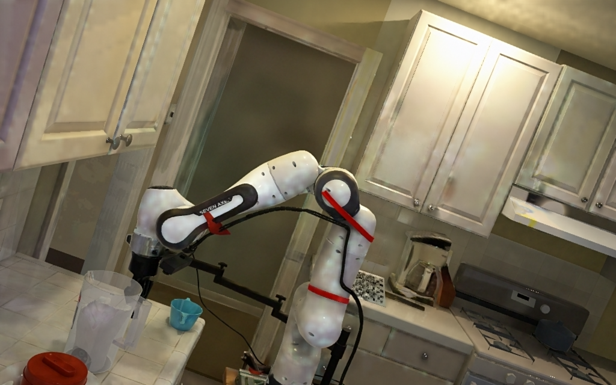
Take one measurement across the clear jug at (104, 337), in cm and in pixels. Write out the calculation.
Real size ≈ 23.2 cm
Opposite edges: (95, 373), (122, 274)
Size in pixels = √((122 - 95)² + (373 - 274)²) = 103 px
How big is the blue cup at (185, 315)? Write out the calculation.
Real size ≈ 8.8 cm
Opposite edges: (170, 306), (195, 322)
Size in pixels = √((195 - 170)² + (322 - 306)²) = 30 px
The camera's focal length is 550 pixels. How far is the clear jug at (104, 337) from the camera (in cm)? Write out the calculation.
Distance = focal length · real size / size in pixels = 550 · 23.2 / 103 = 123.9 cm
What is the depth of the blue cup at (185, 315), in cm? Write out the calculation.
Distance = focal length · real size / size in pixels = 550 · 8.8 / 30 = 161.3 cm
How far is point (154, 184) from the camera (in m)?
3.088
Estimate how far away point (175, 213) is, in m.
1.310
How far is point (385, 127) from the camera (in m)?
2.734
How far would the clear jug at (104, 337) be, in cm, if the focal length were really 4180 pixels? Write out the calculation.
Distance = focal length · real size / size in pixels = 4180 · 23.2 / 103 = 941.5 cm
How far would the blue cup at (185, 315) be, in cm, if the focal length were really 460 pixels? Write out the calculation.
Distance = focal length · real size / size in pixels = 460 · 8.8 / 30 = 134.9 cm
